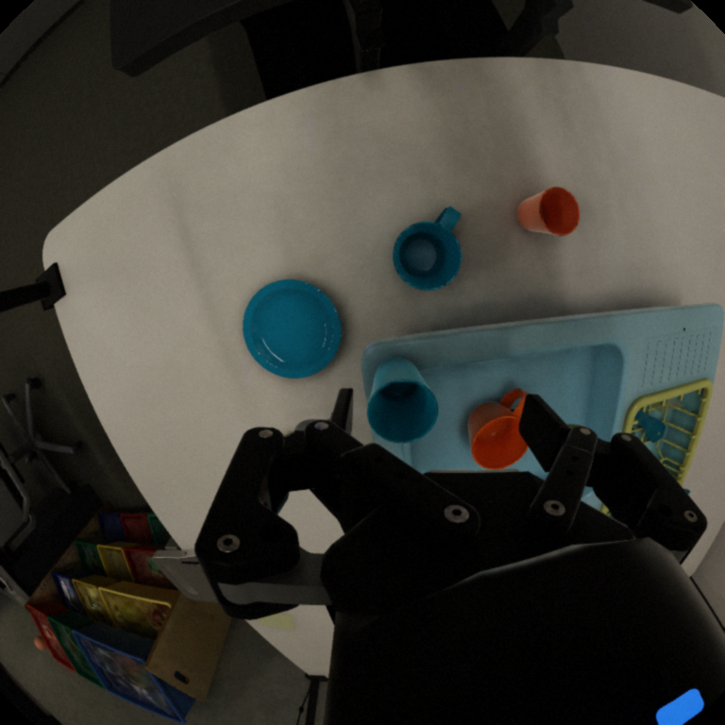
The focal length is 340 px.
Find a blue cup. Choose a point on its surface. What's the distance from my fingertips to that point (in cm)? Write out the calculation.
Where the fingertips would meet: pixel (437, 398), depth ~ 16.8 cm
Blue cup: pixel (396, 418), depth ~ 22.0 cm
Ahead = object depth - fingertip depth = 22.0 - 16.8 = 5.2 cm
Right of the fingertips ~ -1.6 cm
Down from the fingertips ~ 1.9 cm
Distance = sqrt(ahead**2 + right**2 + down**2) = sqrt(5.2**2 + (-1.6)**2 + 1.9**2) = 5.8 cm
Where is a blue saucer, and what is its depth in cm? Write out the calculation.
Location: (282, 337)
Opposite edges: (292, 279), (292, 378)
Size in the image = 378 - 279 = 99 px
Physical size ~ 9.7 cm
Depth = focal length * physical size / size in the image = 340 * 9.7 / 99 = 33.3 cm
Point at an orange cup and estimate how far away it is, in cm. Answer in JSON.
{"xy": [553, 201], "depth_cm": 24.6}
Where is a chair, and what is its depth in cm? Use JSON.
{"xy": [13, 515], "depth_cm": 71.3}
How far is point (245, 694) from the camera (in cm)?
64.9
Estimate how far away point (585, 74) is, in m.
0.211
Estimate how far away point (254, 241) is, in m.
0.295
